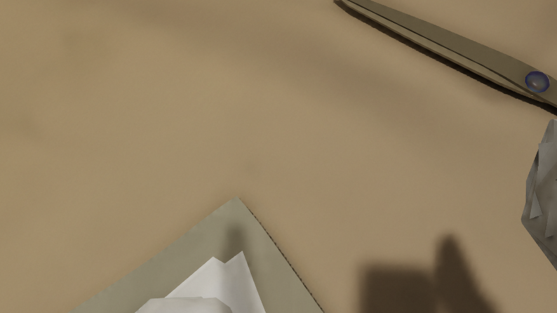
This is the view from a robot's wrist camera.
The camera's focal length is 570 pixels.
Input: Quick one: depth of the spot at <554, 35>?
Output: From the lens, the spot at <554, 35> is about 27.1 centimeters away.
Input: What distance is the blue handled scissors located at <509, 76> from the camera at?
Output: The blue handled scissors located at <509, 76> sits 25.0 centimeters from the camera.
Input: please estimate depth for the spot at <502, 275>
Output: In camera coordinates, the spot at <502, 275> has a depth of 22.8 centimeters.
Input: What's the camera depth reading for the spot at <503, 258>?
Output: Along the camera's viewing axis, the spot at <503, 258> is 23.0 centimeters out.
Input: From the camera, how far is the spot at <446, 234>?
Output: The camera sees the spot at <446, 234> at a depth of 23.3 centimeters.
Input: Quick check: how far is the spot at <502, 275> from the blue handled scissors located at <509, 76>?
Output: Between the spot at <502, 275> and the blue handled scissors located at <509, 76>, the distance is 8.6 centimeters.
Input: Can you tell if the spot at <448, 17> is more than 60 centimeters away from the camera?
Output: no
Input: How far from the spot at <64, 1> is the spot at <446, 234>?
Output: From the spot at <446, 234> to the spot at <64, 1> it is 20.1 centimeters.
